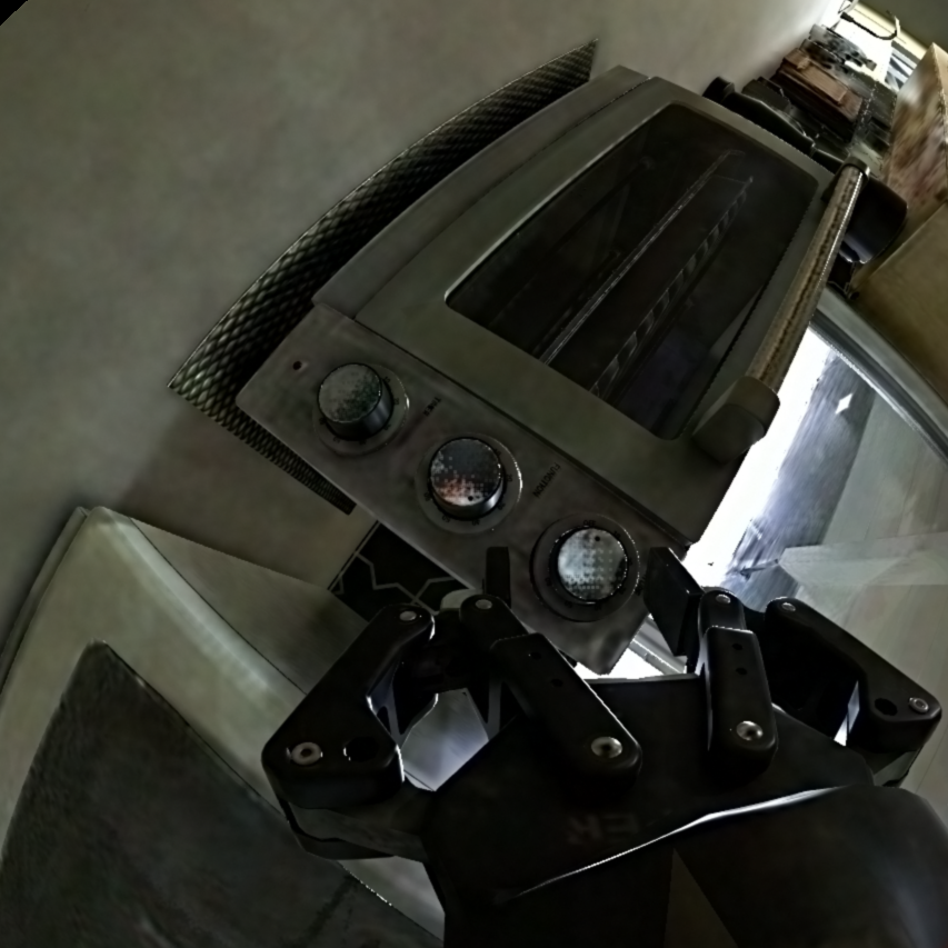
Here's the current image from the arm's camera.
What's the straight-line gap from fingertip to the silver toaster oven?
about 15.1 centimetres
What's the straight-line gap from fingertip to the spot at (347, 371)?
about 12.4 centimetres
What's the straight-line gap from fingertip to the spot at (480, 526)?
about 4.7 centimetres
What's the straight-line gap from fingertip to the spot at (78, 440)?
about 22.8 centimetres
